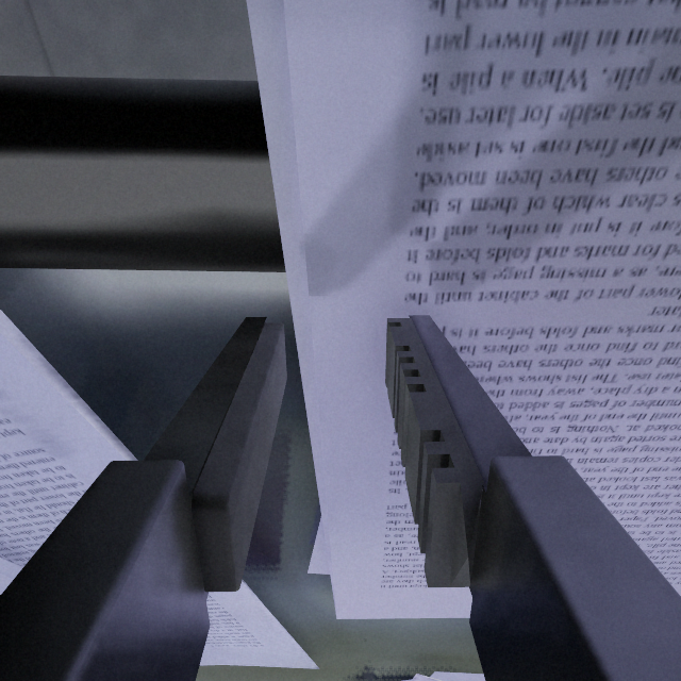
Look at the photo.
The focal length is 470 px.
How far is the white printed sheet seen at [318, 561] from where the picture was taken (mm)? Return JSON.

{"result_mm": 182}

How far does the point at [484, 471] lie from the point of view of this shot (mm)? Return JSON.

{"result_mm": 41}

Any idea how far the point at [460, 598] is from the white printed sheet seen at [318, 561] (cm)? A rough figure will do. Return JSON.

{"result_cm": 7}

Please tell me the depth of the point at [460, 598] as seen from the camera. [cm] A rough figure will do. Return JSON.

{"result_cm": 20}

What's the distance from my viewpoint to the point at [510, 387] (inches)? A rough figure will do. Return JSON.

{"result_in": 4}

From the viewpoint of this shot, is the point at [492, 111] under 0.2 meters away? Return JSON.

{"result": true}

